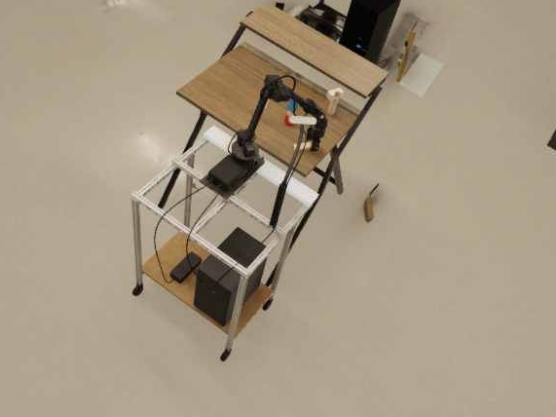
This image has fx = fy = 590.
I'd like the distance from the camera to the surface at (277, 97).
Answer: 6 feet
What is the direct line distance between the surface at (160, 174) and the surface at (277, 97)?
Answer: 2 feet
how far away is the surface at (224, 312) from the camera in this shot
Answer: 8 feet
